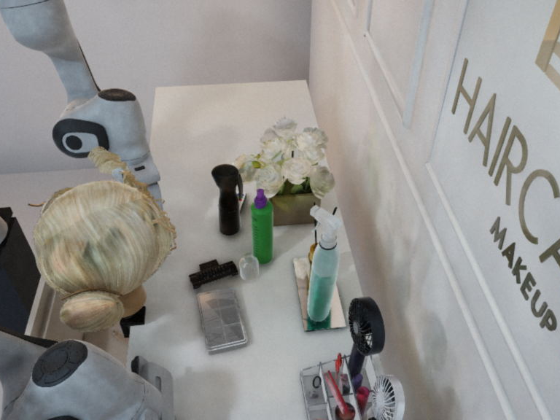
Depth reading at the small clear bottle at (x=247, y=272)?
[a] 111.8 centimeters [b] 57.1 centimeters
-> a
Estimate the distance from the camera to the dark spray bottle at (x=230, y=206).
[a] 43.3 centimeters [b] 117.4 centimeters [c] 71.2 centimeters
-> b
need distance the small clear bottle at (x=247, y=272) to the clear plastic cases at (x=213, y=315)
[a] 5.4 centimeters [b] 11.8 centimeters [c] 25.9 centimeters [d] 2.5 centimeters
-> b
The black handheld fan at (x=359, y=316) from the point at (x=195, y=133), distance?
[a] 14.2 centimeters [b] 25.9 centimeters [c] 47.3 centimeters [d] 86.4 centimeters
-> d
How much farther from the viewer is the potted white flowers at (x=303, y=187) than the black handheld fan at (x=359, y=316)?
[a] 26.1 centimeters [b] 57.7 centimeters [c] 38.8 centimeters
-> c
